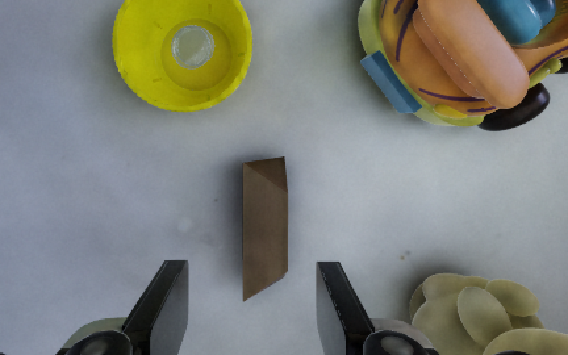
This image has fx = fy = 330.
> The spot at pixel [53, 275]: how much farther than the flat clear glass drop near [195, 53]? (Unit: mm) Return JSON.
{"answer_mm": 34}
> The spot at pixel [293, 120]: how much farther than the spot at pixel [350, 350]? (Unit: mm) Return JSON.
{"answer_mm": 93}
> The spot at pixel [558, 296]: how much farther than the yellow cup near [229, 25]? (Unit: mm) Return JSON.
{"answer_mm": 49}
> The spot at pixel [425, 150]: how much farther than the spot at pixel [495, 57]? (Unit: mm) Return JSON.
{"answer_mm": 69}
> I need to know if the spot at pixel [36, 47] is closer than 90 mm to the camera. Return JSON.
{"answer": false}
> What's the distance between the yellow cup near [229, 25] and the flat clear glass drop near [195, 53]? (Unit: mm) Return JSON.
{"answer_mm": 25}
